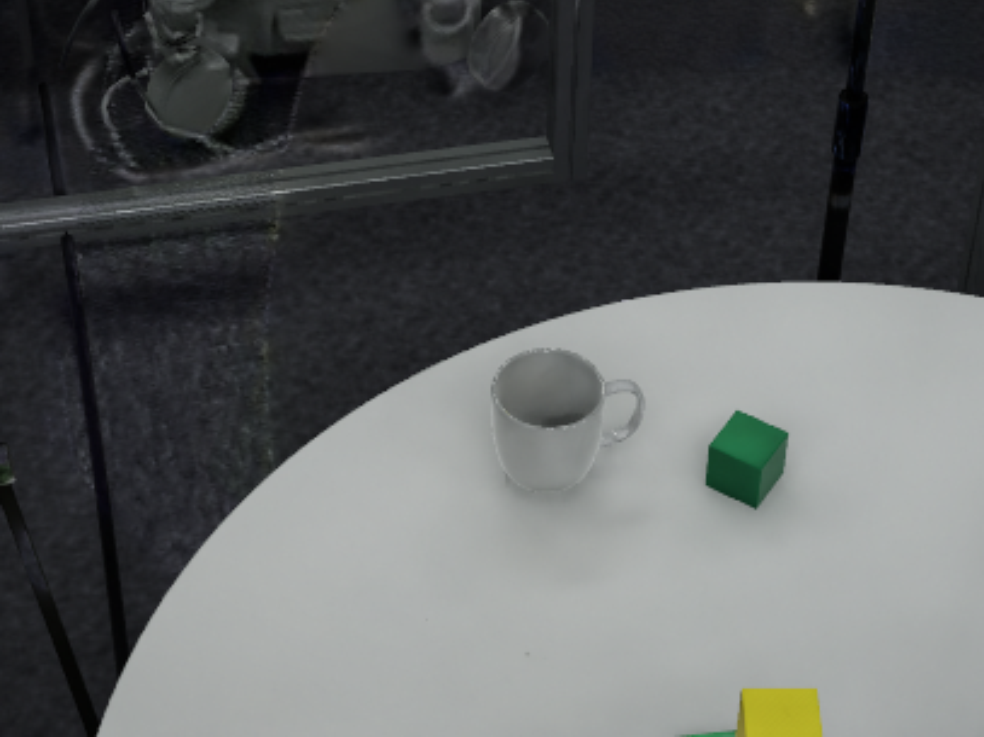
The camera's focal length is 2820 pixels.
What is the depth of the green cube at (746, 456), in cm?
231.6
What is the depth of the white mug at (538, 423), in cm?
229.0
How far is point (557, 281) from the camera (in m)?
3.560
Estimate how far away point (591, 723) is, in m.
2.157
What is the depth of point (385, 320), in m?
3.497
